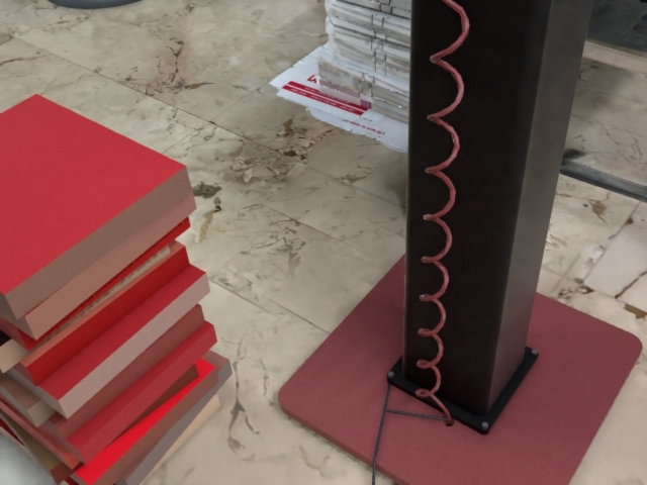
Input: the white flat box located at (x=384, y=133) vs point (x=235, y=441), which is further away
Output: I'd go with the white flat box located at (x=384, y=133).
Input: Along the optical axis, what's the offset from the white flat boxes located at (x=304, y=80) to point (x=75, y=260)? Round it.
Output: Looks like -1.2m.
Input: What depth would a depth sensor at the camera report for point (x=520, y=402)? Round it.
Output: Close to 1.2m.
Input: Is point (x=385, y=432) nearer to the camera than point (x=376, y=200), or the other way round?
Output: Point (x=385, y=432).
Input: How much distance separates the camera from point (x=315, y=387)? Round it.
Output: Roughly 1.3m.
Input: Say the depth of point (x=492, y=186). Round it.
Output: Approximately 0.9m.
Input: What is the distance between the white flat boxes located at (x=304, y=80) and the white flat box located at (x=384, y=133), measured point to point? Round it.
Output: Somewhere around 0.3m.
